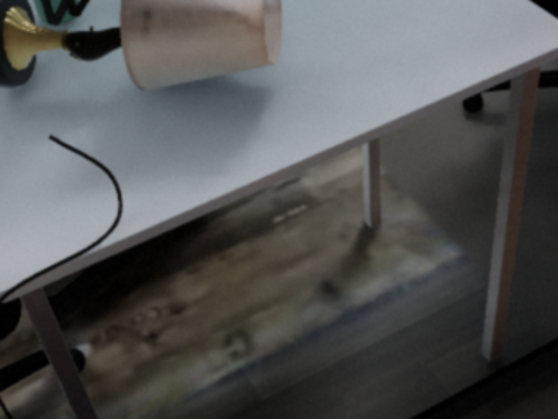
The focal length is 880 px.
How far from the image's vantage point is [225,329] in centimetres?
182.4

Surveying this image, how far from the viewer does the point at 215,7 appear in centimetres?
102.8

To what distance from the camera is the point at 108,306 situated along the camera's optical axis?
189.2 cm

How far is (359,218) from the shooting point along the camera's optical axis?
200.5 cm

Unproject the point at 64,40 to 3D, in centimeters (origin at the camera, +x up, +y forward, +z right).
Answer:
(22.2, 112.7, -28.2)

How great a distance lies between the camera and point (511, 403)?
1.657m

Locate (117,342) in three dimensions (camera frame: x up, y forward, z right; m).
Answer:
(-0.274, 1.825, -0.337)

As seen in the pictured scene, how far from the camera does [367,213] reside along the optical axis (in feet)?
6.443

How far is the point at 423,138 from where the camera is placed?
2.169 metres

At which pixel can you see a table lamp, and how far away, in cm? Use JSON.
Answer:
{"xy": [246, 25], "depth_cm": 102.8}

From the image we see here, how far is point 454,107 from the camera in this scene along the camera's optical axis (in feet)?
7.345
